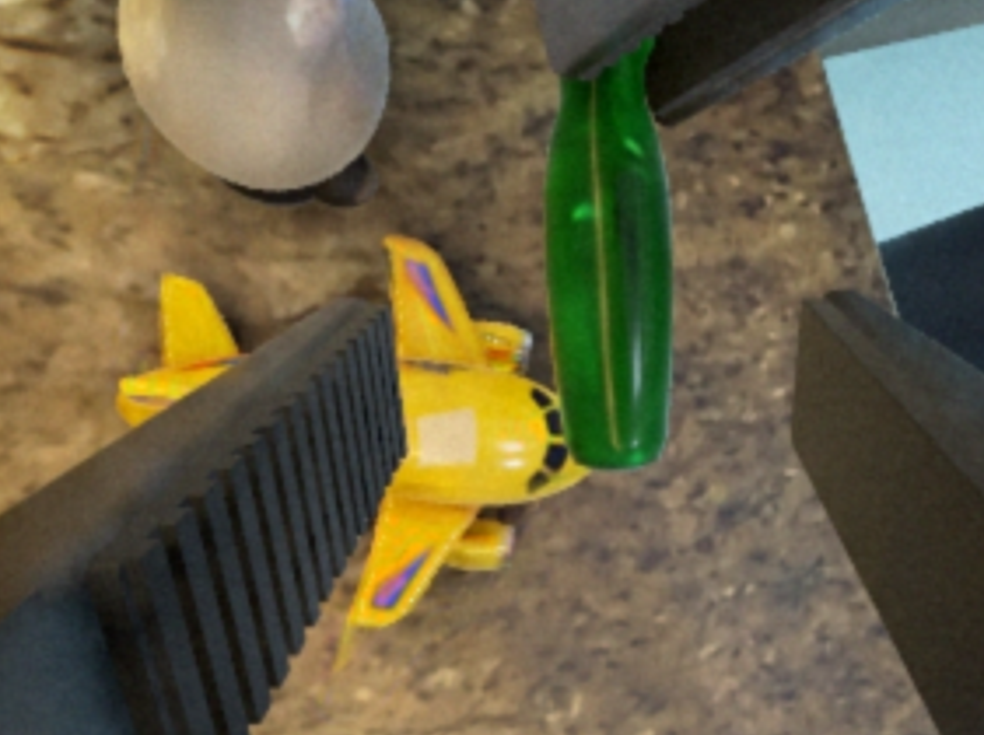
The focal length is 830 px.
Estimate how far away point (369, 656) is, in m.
0.264
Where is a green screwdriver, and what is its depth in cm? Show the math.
Position in the image: (628, 337)
Opposite edges: (543, 255), (671, 255)
Size in pixels = 671 − 543 = 128 px
Physical size ≈ 2.2 cm
Depth = focal length × physical size / size in pixels = 830 × 2.2 / 128 = 14.3 cm
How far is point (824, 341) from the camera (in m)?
0.094
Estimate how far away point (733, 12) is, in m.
0.143
